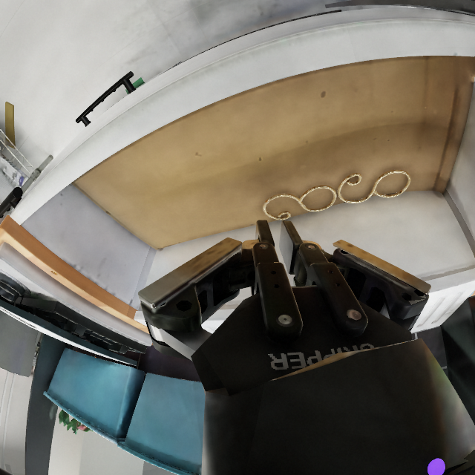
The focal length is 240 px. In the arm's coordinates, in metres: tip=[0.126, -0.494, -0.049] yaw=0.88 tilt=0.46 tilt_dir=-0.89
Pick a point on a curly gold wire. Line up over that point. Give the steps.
Curly gold wire: at (354, 182)
Going straight down, the gripper lands at: (273, 191)
Offset right in the picture ≈ 0.069 m
Offset up in the picture ≈ 0.018 m
Picture right, in the arm's axes = (cos(yaw), sin(yaw)) = (cos(0.88), sin(0.88)) = (0.637, 0.771)
Picture up, in the arm's axes = (-sin(yaw), cos(yaw)) = (-0.771, 0.637)
Move = offset right × picture right + offset up × picture up = 0.069 × (0.637, 0.771) + 0.018 × (-0.771, 0.637) = (0.030, 0.065) m
New position = tip + move = (0.126, -0.494) + (0.030, 0.065) = (0.156, -0.429) m
Length of the move = √(0.030² + 0.065²) = 0.072 m
Lined up before moving (within 0.02 m)? 0.072 ≥ 0.02, so no
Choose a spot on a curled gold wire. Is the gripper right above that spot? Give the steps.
Curled gold wire: at (305, 194)
Going straight down, the gripper lands at: (273, 191)
Offset right in the picture ≈ 0.029 m
Offset up in the picture ≈ 0.002 m
Picture right, in the arm's axes = (cos(yaw), sin(yaw)) = (cos(0.88), sin(0.88)) = (0.637, 0.771)
Picture up, in the arm's axes = (-sin(yaw), cos(yaw)) = (-0.771, 0.637)
Move = offset right × picture right + offset up × picture up = 0.029 × (0.637, 0.771) + 0.002 × (-0.771, 0.637) = (0.017, 0.024) m
New position = tip + move = (0.126, -0.494) + (0.017, 0.024) = (0.143, -0.470) m
Length of the move = √(0.017² + 0.024²) = 0.029 m
Lined up (within 0.02 m)? 0.029 ≥ 0.02, so no
